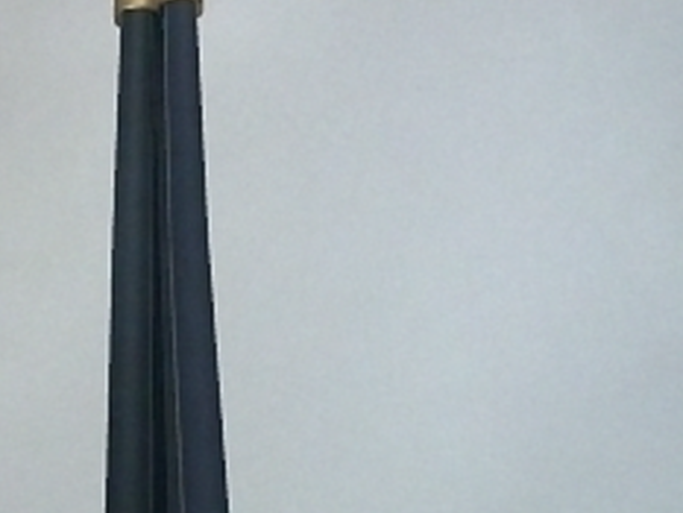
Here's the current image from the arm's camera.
Q1. In three-dimensional space, how far apart are pixel (212, 452) and pixel (309, 464)?
A1. 40.6 cm

Q2. Taking 30 cm as the threshold, is pixel (247, 227) beyond it from the camera? True or false?
A2. true

Q3. What's the distance from my viewpoint to pixel (309, 464)?
A3. 57.1 cm

Q4. What's the camera's distance to pixel (614, 45)?
A4. 73.0 cm

Q5. What's the range from the camera to pixel (473, 344)?
A5. 60.8 cm

Q6. Pick the nearer of pixel (233, 464) and pixel (212, 452).
A6. pixel (212, 452)

Q7. Compute the depth of pixel (230, 27) in camera coordinates.
A7. 74.5 cm

